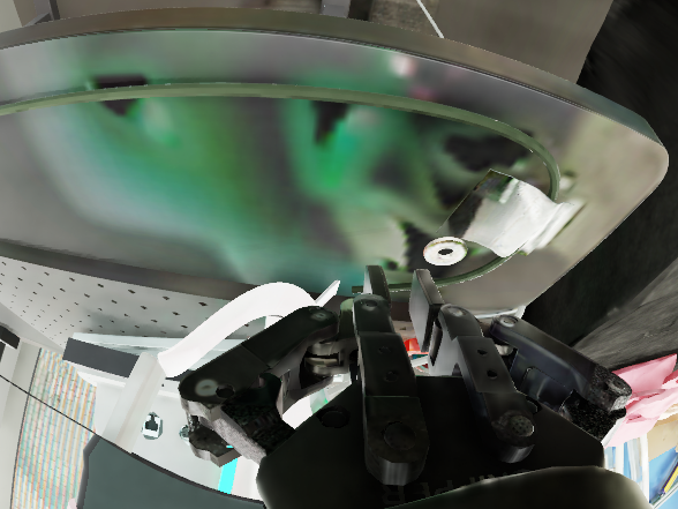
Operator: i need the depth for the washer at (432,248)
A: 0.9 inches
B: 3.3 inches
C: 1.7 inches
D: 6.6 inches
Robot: D
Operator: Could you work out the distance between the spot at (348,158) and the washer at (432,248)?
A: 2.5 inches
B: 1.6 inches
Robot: A
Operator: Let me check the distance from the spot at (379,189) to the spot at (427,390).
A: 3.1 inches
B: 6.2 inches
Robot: A
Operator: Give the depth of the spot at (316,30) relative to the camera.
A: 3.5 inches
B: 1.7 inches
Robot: A
